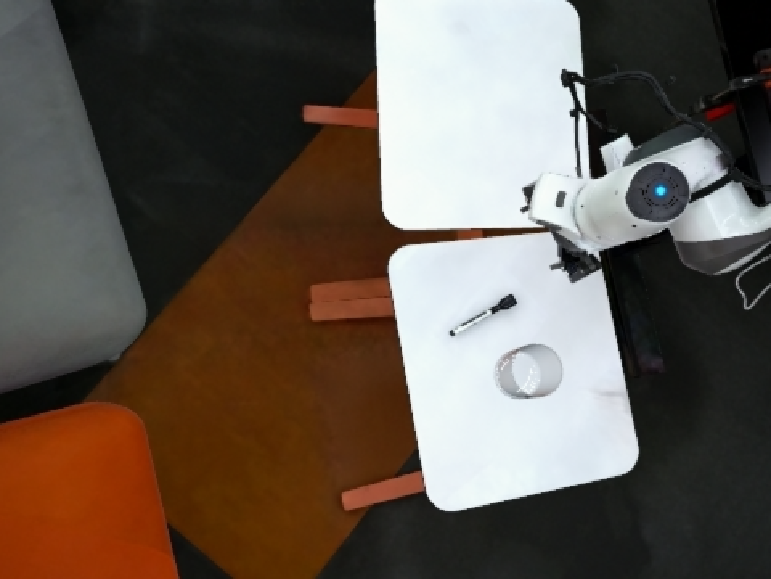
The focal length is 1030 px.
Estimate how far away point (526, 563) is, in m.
2.23
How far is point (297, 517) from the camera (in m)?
2.17
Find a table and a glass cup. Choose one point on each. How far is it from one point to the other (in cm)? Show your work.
Table: at (588, 433), depth ≈ 164.0 cm
Glass cup: at (521, 372), depth ≈ 163.5 cm
Difference across the image ≈ 14.6 cm
Depth difference = 164.0 − 163.5 = 0.5 cm
Straight-line distance = √(difference across the image² + depth difference²) = √(14.6² + 0.5²) = 14.6 cm
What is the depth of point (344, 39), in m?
2.36
